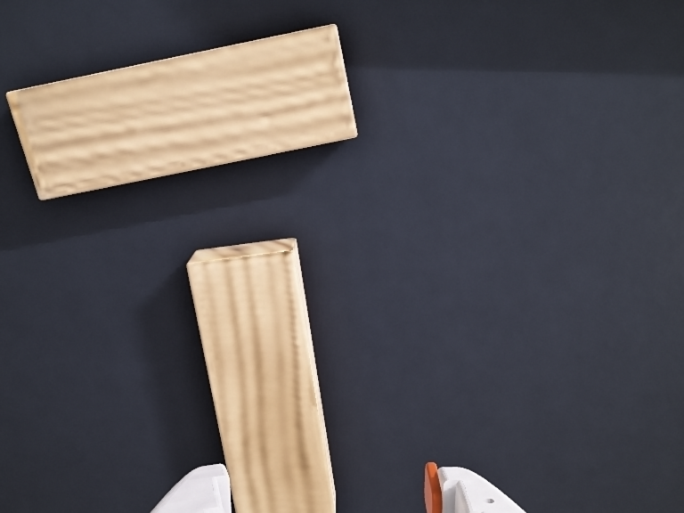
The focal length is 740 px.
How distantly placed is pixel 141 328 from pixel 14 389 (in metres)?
0.033

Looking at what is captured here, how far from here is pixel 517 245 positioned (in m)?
0.159

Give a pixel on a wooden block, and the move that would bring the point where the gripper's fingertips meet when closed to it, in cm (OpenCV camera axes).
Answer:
(258, 319), offset (-1.8, -2.6, 2.3)

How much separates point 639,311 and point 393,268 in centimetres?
5.6

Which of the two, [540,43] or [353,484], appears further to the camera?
[353,484]

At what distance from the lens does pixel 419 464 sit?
17.4 centimetres

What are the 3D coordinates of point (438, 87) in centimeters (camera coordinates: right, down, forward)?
(2.0, -3.4, 15.0)

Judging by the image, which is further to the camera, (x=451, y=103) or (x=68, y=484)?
(x=68, y=484)

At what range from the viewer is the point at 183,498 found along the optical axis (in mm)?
112

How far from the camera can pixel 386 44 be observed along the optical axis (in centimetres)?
14.7

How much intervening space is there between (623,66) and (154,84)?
0.093 metres

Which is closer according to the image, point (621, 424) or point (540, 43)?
point (540, 43)

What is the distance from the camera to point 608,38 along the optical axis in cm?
14.7

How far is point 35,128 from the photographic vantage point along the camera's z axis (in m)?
0.141

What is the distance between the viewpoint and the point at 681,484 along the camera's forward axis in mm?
176

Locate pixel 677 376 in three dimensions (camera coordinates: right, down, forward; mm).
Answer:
(77, 27, 168)

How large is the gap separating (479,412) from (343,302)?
0.042m

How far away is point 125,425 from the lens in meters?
0.171
